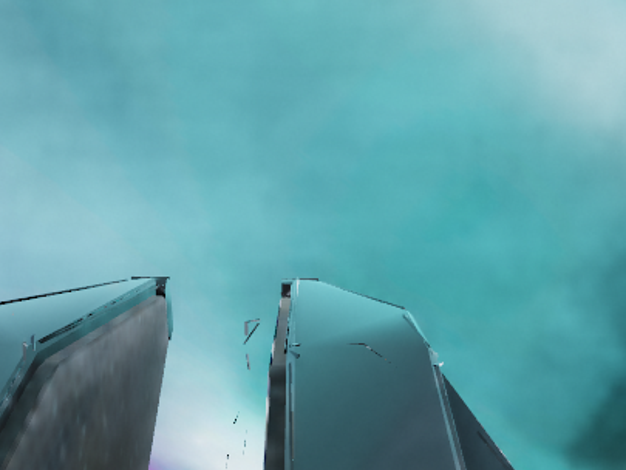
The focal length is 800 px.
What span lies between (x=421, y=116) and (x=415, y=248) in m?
0.016

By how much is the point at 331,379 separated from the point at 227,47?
0.054 meters

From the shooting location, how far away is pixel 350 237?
0.094 meters

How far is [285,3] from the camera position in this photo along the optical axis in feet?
0.270

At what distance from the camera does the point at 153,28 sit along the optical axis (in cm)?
8.3

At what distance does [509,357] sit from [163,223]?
1.84 inches

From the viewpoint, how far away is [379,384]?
37 mm

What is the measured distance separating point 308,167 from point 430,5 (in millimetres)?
22

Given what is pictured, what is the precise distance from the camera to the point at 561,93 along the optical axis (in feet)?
0.289

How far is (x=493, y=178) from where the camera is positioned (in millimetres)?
92

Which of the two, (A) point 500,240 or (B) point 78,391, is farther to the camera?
(A) point 500,240

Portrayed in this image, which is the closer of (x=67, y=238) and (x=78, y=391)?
(x=78, y=391)

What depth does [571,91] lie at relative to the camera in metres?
0.088

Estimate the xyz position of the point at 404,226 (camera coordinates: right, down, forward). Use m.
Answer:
(0.011, -0.001, 0.094)

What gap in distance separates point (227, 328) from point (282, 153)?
0.078 ft

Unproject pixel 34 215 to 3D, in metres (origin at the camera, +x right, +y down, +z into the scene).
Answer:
(-0.032, -0.002, 0.091)

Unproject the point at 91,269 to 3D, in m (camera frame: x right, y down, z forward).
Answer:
(-0.026, 0.004, 0.095)

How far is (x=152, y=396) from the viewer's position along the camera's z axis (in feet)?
0.208

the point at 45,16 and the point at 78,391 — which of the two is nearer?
the point at 78,391

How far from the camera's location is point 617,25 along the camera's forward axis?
8.5cm

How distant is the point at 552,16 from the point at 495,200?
2.2 cm
